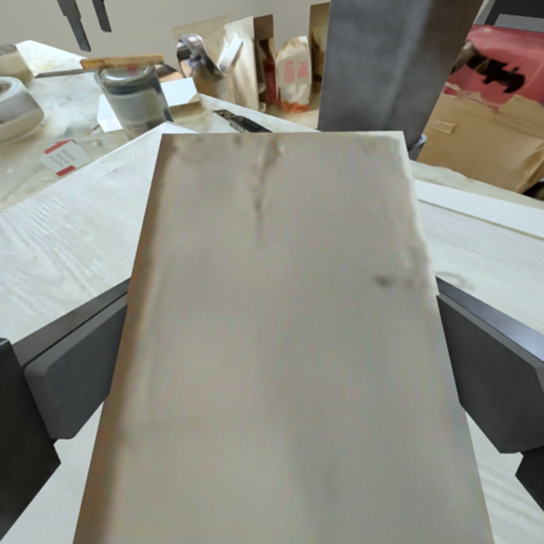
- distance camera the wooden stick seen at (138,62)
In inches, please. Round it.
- About 12 inches.
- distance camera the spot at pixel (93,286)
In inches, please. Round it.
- About 7 inches.
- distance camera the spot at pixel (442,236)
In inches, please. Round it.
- About 8 inches.
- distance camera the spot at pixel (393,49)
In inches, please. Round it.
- About 12 inches.
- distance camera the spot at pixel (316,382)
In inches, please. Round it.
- About 2 inches.
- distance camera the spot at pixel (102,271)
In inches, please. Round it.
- About 7 inches.
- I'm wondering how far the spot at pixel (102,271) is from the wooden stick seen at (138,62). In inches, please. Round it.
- Estimated: 11 inches.
